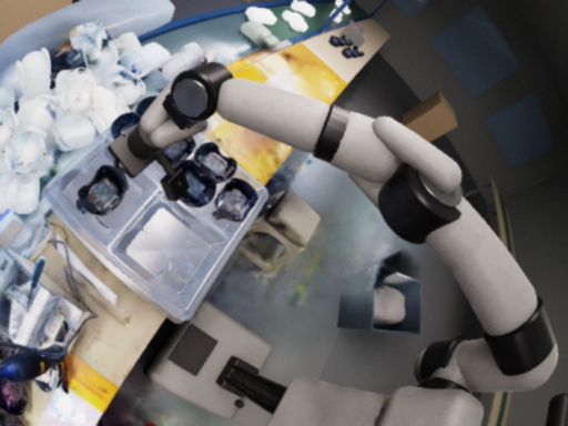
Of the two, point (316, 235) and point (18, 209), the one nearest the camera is point (18, 209).
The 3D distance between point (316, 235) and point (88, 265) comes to 152.4 centimeters.
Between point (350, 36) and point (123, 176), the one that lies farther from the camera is point (350, 36).
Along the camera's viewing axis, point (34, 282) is 24.7 centimeters out.
